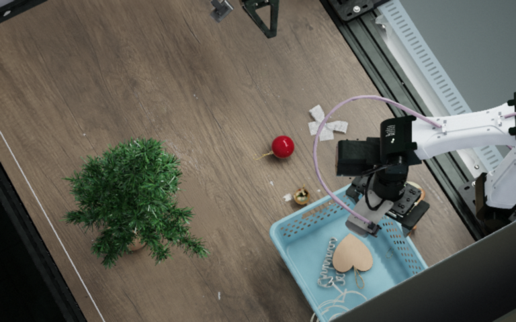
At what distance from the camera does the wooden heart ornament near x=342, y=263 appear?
3.72 m, roughly.

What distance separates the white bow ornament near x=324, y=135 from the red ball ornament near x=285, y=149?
approx 0.09 m

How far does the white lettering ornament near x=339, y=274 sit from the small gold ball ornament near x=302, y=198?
Best guess: 0.16 m.

